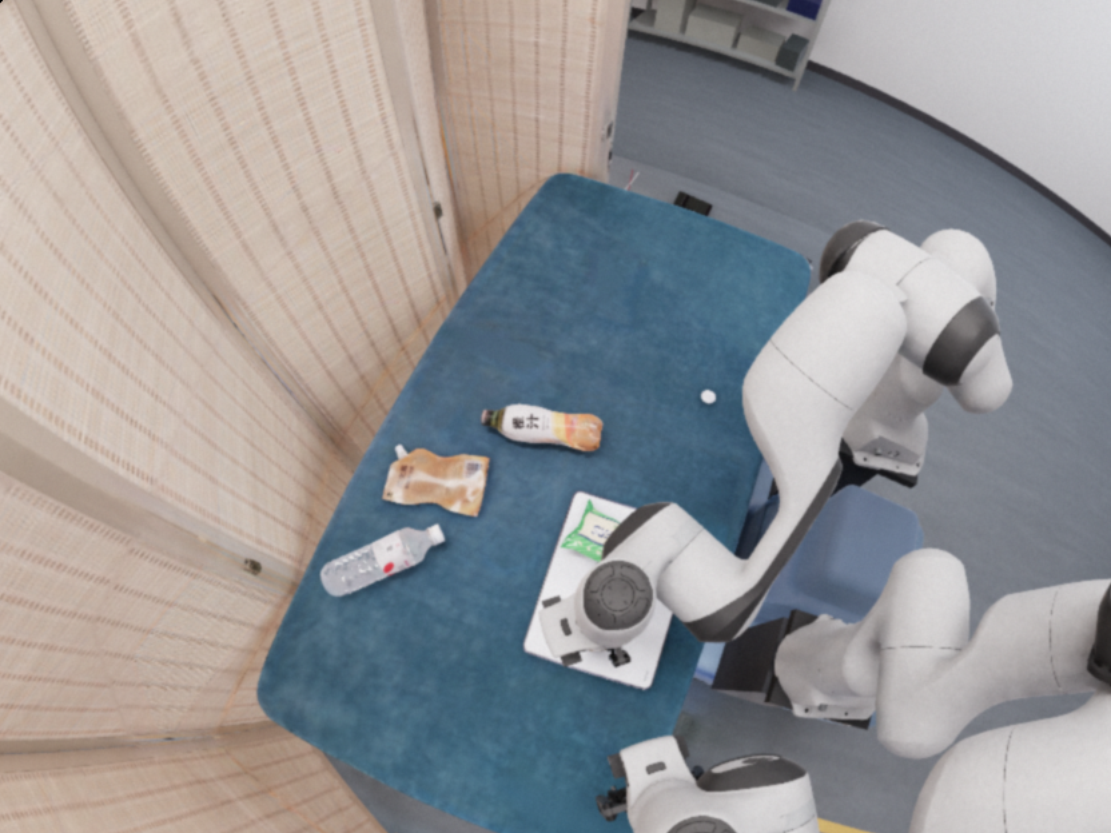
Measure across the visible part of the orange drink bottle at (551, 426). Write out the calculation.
Physical size ≈ 19.9 cm
Edge pixels: (490, 418), (600, 434)
Size in pixels = sqrt((600 - 490)^2 + (434 - 418)^2) = 111 px
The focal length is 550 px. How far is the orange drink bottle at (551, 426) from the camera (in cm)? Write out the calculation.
Distance = focal length * physical size / size in pixels = 550 * 19.9 / 111 = 98.6 cm
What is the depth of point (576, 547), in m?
0.890
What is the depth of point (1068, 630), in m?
0.369
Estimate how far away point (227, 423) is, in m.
0.752
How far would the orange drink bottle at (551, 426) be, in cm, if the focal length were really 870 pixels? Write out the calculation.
Distance = focal length * physical size / size in pixels = 870 * 19.9 / 111 = 156.0 cm
